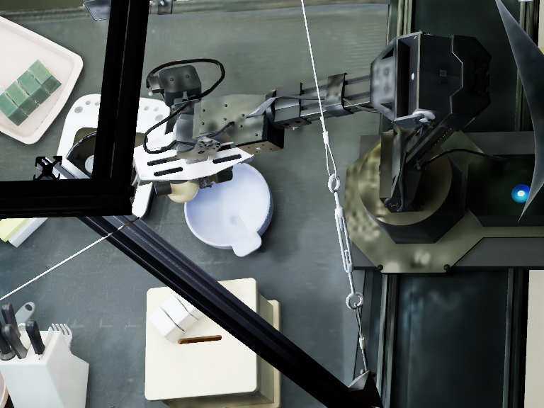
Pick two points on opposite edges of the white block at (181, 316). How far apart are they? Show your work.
Physical span ≈ 5.0 cm
Opposite edges: (166, 299), (192, 327)
Apparent span = √((192 − 166)² + (327 − 299)²) = 38 px
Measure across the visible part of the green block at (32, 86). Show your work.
Physical span ≈ 4.9 cm
Opposite edges: (21, 75), (45, 99)
Apparent span = √((45 − 21)² + (99 − 75)²) = 34 px
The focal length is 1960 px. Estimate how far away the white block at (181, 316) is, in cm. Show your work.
Distance = focal length × physical span / apparent span = 1960 × 5.0 / 38 = 257.9 cm
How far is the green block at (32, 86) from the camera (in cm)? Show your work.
Distance = focal length × physical span / apparent span = 1960 × 4.9 / 34 = 282.5 cm
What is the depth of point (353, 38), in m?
2.708
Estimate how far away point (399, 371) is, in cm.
253.2
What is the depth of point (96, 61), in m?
2.826
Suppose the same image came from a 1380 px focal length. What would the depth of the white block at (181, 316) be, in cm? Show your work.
Distance = focal length × physical span / apparent span = 1380 × 5.0 / 38 = 181.6 cm
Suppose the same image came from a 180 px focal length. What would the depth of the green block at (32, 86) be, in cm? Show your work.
Distance = focal length × physical span / apparent span = 180 × 4.9 / 34 = 25.9 cm
